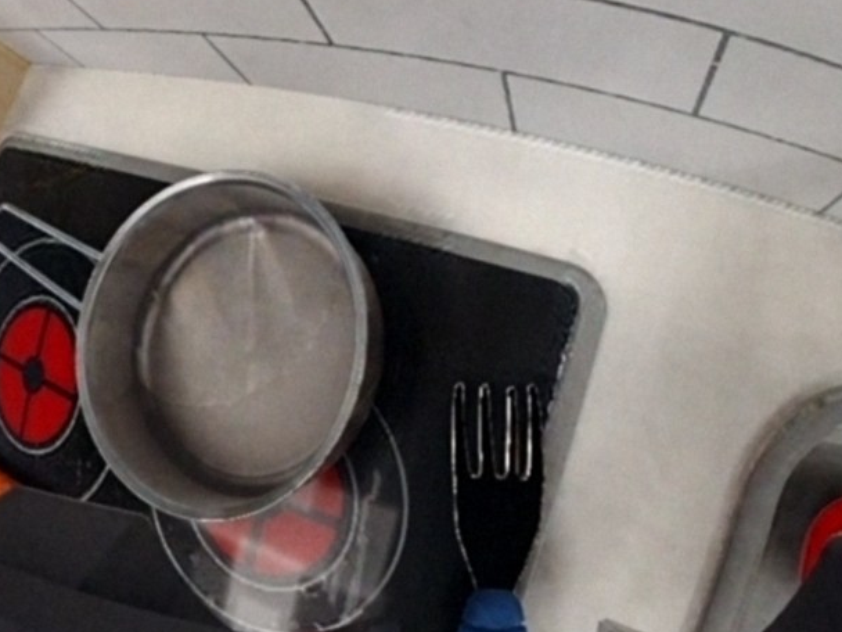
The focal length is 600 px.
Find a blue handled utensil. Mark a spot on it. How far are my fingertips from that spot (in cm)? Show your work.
Where the fingertips would meet: pixel (497, 631), depth ~ 13.8 cm
Blue handled utensil: pixel (493, 562), depth ~ 15.2 cm
Forward = object depth - fingertip depth = 15.2 - 13.8 = 1.4 cm
Right of the fingertips ~ -0.1 cm
Down from the fingertips ~ -1.4 cm
Straight-line distance = sqrt(forward**2 + right**2 + down**2) = sqrt(1.4**2 + (-0.1)**2 + (-1.4)**2) = 2.0 cm
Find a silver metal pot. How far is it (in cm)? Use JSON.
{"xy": [267, 348], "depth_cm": 17.4}
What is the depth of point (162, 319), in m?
0.179
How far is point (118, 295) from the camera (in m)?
0.166
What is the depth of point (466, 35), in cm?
13.4
